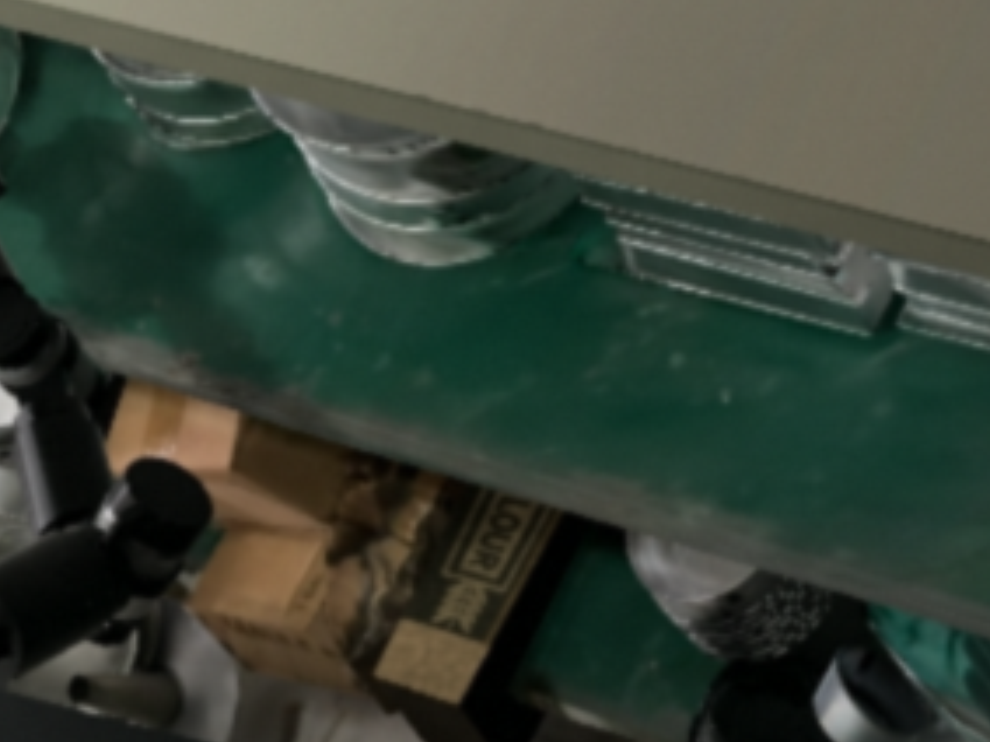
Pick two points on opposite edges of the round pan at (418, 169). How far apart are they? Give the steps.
Physical size ≈ 17.1 cm
Edge pixels: (318, 169), (520, 173)
Size in the image = √((520 - 318)² + (173 - 169)²) = 202 px
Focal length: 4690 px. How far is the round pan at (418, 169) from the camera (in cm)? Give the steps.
Distance from the camera = focal length × physical size / size in the image = 4690 × 17.1 / 202 = 397.0 cm
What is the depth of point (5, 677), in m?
3.36
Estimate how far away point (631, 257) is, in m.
3.79
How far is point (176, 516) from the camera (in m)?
3.48
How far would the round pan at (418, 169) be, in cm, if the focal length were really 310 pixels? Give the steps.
Distance from the camera = focal length × physical size / size in the image = 310 × 17.1 / 202 = 26.2 cm
